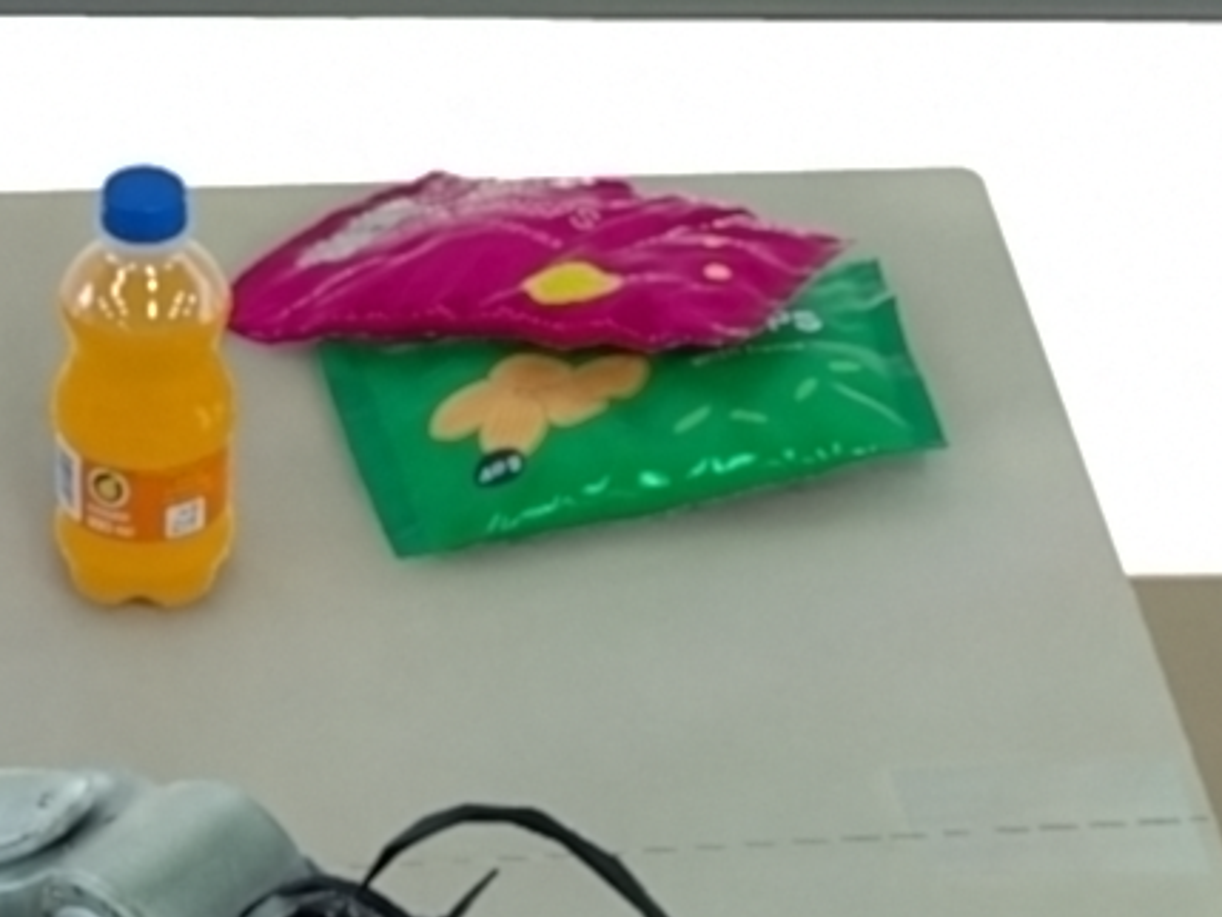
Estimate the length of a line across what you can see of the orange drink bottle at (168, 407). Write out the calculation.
Real span ≈ 6.0 cm
Edge pixels: (51, 411), (233, 405)
Apparent span = √((233 - 51)² + (411 - 405)²) = 182 px
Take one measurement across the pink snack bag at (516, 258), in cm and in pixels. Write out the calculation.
Real span ≈ 21.5 cm
Edge pixels: (259, 256), (834, 261)
Apparent span = √((834 - 259)² + (261 - 256)²) = 575 px
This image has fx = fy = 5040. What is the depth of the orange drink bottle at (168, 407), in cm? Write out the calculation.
Distance = focal length · real span / apparent span = 5040 · 6.0 / 182 = 166.2 cm
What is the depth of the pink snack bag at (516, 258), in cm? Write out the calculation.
Distance = focal length · real span / apparent span = 5040 · 21.5 / 575 = 188.5 cm
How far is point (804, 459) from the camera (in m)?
1.77
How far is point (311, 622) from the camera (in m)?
1.72
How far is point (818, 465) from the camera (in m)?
1.78
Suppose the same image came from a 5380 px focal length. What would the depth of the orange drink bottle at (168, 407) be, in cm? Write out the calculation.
Distance = focal length · real span / apparent span = 5380 · 6.0 / 182 = 177.4 cm
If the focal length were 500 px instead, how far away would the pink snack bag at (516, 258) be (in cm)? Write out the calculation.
Distance = focal length · real span / apparent span = 500 · 21.5 / 575 = 18.7 cm
